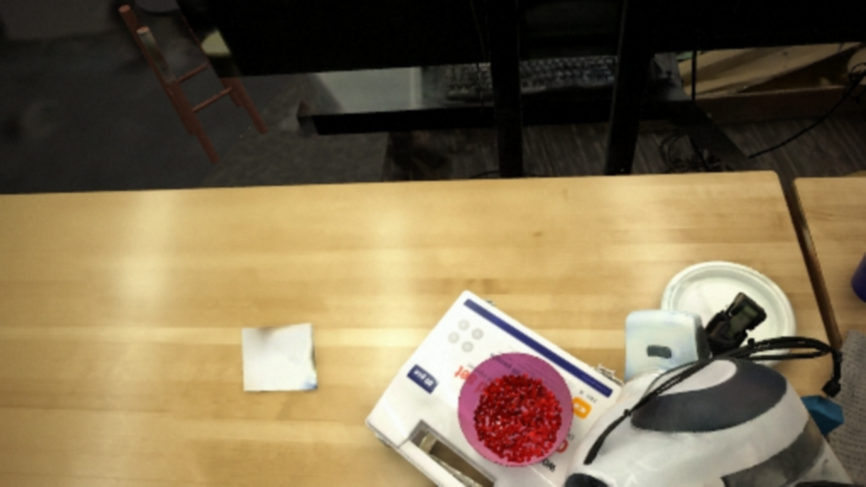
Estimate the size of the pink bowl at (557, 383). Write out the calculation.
Actual size ≈ 12.0 cm
Opposite edges: (515, 351), (515, 466)
Apparent size = 466 - 351 = 115 px
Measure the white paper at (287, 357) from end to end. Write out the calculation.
Actual size ≈ 9.9 cm
Opposite edges: (243, 361), (314, 356)
Apparent size = √((314 - 243)² + (361 - 356)²) = 71 px
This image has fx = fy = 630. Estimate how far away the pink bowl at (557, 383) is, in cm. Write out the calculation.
Distance from the camera = focal length × actual size / apparent size = 630 × 12.0 / 115 = 65.7 cm
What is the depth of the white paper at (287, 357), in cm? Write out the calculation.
Distance from the camera = focal length × actual size / apparent size = 630 × 9.9 / 71 = 87.8 cm
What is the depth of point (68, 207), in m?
1.087
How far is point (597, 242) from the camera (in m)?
0.894
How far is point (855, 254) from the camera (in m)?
0.828
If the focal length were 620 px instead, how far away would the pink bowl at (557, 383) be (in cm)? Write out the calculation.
Distance from the camera = focal length × actual size / apparent size = 620 × 12.0 / 115 = 64.7 cm
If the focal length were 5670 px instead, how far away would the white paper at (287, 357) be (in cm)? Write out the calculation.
Distance from the camera = focal length × actual size / apparent size = 5670 × 9.9 / 71 = 790.6 cm
